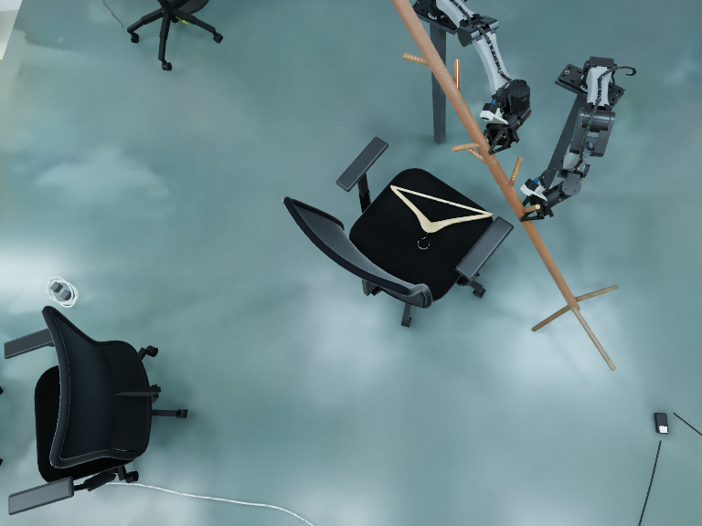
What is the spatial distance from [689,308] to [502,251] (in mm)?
847

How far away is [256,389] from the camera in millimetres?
2452

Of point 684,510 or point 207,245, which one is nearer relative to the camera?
point 684,510

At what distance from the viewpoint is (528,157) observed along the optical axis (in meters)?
2.561

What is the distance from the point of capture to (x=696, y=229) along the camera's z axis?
2.304 metres

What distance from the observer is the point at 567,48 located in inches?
106.75

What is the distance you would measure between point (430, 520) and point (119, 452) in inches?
52.09

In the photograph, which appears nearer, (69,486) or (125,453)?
(69,486)

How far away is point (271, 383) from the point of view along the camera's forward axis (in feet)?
8.034

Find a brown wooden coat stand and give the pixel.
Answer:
[456,99]

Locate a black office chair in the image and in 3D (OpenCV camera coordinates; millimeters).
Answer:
(387,247), at (153, -68, 2072)

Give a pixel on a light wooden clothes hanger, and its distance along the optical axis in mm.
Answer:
[424, 226], 2055 mm

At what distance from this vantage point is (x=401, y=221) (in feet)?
6.877

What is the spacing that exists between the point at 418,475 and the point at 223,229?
5.346 feet

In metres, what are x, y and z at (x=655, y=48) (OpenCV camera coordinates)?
(1.627, -1.144, 2.616)

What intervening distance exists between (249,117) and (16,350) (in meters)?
1.739

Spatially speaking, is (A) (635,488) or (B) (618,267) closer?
(A) (635,488)

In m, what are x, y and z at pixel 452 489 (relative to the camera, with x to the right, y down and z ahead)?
(0.449, 1.001, 2.160)

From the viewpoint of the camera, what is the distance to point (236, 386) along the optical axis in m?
2.475

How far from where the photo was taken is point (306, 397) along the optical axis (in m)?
2.395
